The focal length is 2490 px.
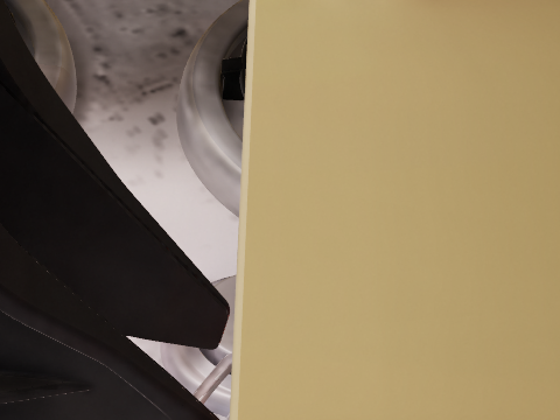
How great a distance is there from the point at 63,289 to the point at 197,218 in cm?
23.7

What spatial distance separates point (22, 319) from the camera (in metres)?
0.434

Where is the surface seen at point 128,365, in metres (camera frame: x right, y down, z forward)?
(-0.028, 0.028, 0.455)

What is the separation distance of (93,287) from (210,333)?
26 millimetres

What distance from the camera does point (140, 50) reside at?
2.432 ft

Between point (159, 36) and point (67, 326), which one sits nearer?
point (67, 326)

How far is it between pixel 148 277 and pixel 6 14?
0.203 ft

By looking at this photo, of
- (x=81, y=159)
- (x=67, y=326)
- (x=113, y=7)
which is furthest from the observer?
(x=113, y=7)

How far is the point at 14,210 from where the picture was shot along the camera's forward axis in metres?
0.481

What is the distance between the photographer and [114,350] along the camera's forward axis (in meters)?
0.452

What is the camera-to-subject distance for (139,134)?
0.709 m

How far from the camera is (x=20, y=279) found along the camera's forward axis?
1.422ft

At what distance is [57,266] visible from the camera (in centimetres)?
49.1

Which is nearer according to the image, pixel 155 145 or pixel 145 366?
pixel 145 366

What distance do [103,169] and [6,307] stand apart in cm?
5.5

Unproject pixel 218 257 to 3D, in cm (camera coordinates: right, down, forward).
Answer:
(-1.6, 1.3, 67.0)

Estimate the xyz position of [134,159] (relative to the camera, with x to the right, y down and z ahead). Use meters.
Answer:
(-0.041, -0.014, 0.701)

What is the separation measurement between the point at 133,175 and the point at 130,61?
0.178ft

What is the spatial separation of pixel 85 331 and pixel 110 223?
41mm

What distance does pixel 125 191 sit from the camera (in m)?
0.482

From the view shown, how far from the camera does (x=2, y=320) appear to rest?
446 millimetres

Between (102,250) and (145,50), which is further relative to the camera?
(145,50)

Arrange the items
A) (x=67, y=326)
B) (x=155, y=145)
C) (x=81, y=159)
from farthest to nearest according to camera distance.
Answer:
(x=155, y=145) > (x=81, y=159) > (x=67, y=326)
